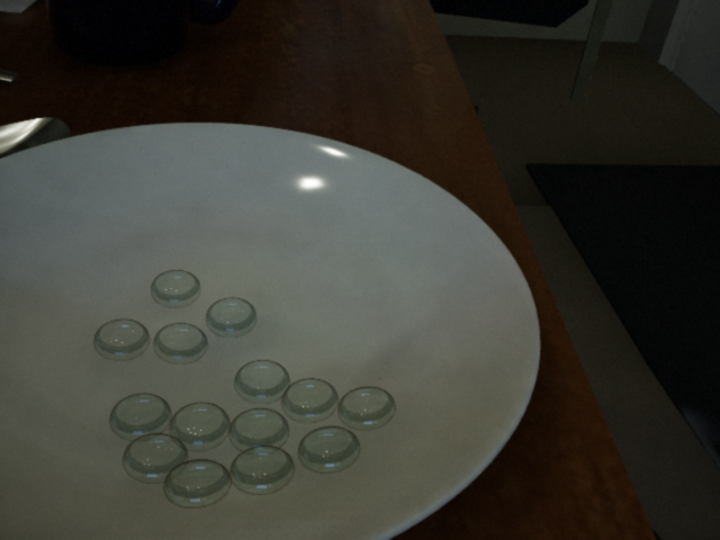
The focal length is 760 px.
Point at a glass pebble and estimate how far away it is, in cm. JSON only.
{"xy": [307, 401], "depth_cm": 22.8}
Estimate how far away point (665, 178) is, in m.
2.06
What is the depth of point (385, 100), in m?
0.45
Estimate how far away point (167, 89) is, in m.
0.43
